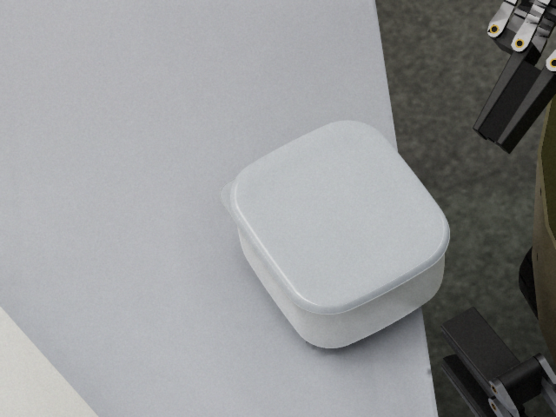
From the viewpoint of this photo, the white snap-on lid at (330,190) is five feet away.
